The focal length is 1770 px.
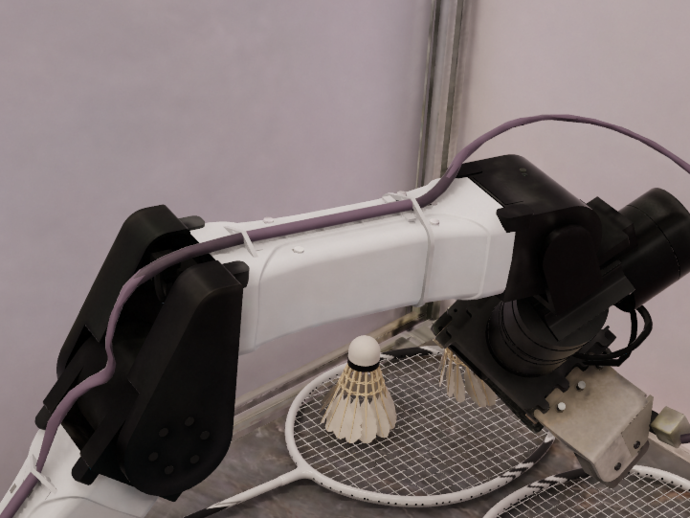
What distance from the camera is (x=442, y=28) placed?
152.9 cm

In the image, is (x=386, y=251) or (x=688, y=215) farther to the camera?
(x=688, y=215)

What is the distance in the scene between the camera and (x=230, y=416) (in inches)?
36.43

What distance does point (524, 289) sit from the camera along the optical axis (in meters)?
1.013

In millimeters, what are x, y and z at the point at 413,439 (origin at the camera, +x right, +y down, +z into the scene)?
(57, 150, 1473)

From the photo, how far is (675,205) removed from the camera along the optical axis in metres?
1.081

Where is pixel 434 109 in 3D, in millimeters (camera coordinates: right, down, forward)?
(80, -133, 1571)

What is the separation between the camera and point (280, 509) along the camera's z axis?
139.9 cm

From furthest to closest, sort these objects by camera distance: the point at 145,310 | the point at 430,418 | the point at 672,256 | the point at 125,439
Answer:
the point at 430,418, the point at 672,256, the point at 145,310, the point at 125,439

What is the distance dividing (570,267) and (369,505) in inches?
17.79

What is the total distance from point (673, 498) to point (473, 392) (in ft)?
0.796

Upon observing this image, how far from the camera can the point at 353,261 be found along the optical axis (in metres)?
0.946

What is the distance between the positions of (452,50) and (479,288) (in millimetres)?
583

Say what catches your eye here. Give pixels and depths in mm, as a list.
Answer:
- badminton racket (539, 452): 1461 mm
- white shuttlecock (471, 380): 1276 mm

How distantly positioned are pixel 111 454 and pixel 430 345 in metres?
0.721

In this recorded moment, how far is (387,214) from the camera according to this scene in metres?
0.967

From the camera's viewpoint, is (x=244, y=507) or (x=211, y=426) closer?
(x=211, y=426)

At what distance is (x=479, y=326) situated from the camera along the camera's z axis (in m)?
1.161
